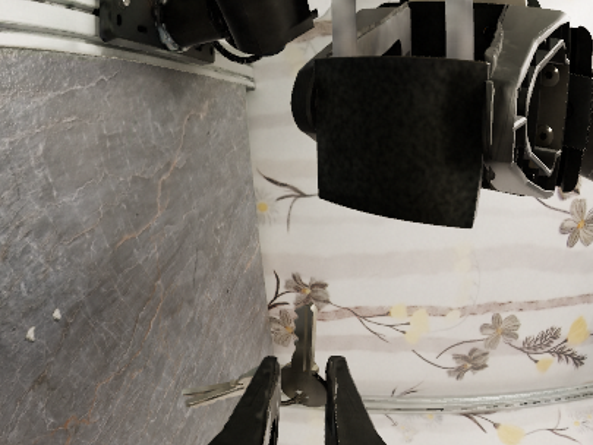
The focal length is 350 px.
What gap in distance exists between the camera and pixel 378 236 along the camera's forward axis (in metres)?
0.67

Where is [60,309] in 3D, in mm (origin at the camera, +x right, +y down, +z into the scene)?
(-186, 67, 226)

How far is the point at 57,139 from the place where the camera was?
0.743 feet

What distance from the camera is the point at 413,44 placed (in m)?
0.11

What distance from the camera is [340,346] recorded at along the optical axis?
0.76 metres

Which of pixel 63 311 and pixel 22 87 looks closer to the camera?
pixel 22 87

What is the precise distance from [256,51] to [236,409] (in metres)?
0.31

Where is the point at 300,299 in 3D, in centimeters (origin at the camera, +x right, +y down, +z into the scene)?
(0.9, 16.7, 74.6)

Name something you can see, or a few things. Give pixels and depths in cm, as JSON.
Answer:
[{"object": "black padlock", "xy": [420, 107], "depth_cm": 5.1}]

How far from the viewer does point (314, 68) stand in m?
0.06

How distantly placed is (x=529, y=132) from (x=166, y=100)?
0.38 m

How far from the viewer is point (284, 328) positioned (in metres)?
0.78

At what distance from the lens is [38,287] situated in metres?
0.21

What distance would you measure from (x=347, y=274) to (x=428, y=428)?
424 millimetres

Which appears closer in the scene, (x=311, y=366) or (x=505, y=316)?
(x=311, y=366)

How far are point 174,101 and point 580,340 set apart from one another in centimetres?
95.8

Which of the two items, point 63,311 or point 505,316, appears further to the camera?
point 505,316

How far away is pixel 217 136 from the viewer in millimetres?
503
